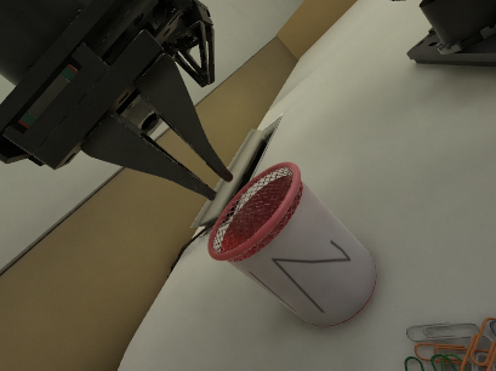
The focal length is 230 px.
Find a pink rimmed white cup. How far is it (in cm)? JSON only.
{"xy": [294, 255], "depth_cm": 14.2}
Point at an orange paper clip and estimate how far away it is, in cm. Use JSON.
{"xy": [486, 361], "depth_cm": 9.8}
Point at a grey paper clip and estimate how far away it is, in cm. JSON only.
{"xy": [446, 324], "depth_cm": 11.8}
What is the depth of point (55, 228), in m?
0.473
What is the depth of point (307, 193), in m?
0.154
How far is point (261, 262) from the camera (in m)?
0.146
